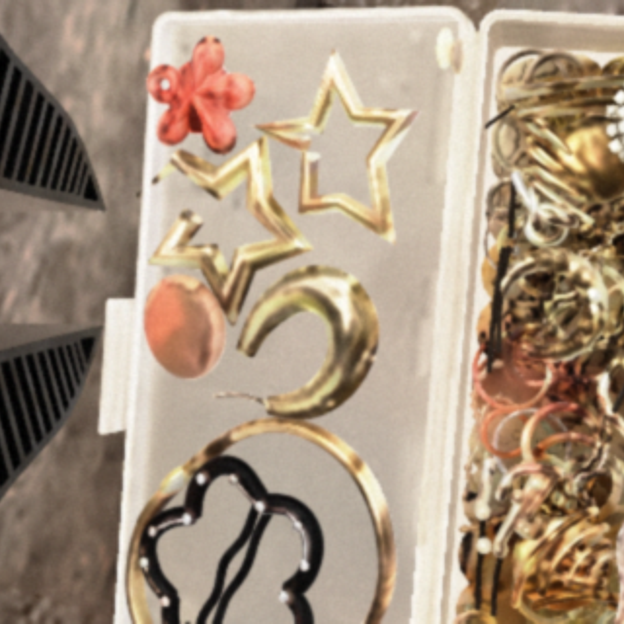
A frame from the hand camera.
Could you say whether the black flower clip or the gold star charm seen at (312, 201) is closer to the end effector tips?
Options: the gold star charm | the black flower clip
the gold star charm
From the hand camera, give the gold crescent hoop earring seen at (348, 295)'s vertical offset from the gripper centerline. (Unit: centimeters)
down by 0.6 cm
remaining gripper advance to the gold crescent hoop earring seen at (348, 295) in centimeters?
2.8 cm
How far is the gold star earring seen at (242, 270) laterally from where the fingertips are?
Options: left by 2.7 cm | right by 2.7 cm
right by 2.7 cm
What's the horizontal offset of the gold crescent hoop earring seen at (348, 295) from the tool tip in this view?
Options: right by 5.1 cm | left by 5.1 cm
right by 5.1 cm
